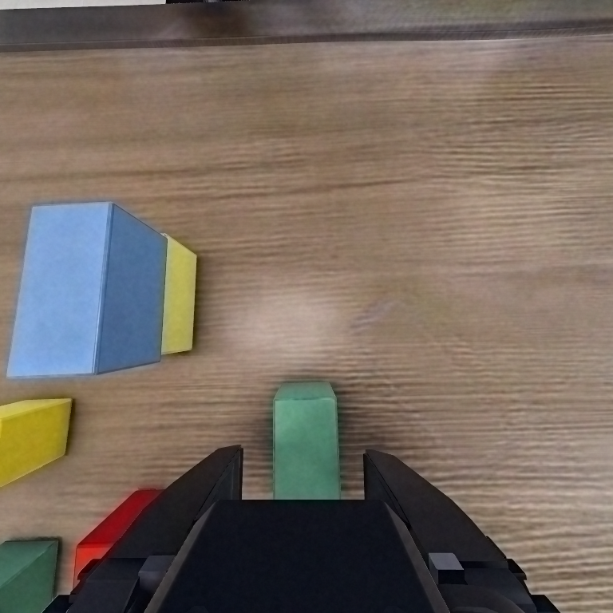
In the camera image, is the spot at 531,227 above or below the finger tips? above
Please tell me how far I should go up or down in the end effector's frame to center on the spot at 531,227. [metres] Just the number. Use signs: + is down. -0.127
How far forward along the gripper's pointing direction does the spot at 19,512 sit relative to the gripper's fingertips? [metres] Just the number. 0.030
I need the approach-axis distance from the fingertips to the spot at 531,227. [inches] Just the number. 1.1
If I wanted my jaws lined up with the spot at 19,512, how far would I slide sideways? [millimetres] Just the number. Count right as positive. -158
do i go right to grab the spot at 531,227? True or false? true
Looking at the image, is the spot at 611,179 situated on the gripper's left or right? right
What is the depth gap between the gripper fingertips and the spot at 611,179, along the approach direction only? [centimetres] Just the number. 2.9
